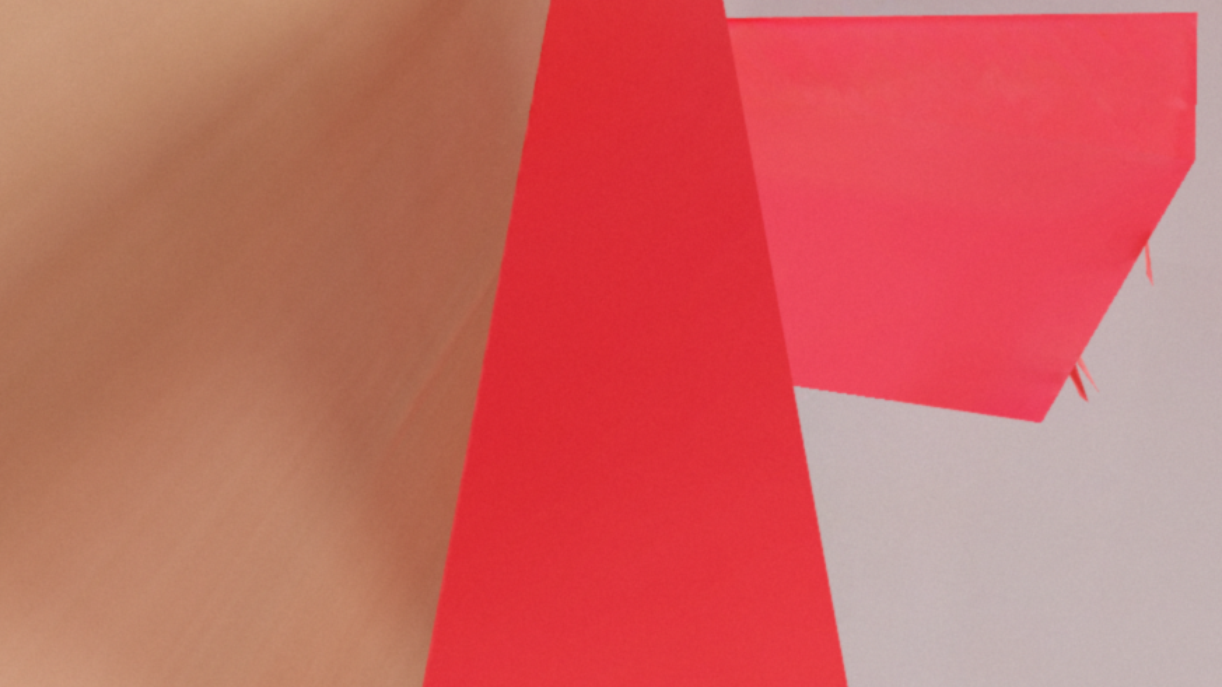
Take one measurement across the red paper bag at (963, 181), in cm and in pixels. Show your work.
Actual span ≈ 32.1 cm
Edge pixels: (962, 15), (966, 411)
Apparent span = sqrt((966 - 962)^2 + (411 - 15)^2) = 396 px
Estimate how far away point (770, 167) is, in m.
0.517
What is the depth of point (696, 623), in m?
0.075
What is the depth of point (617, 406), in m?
0.093
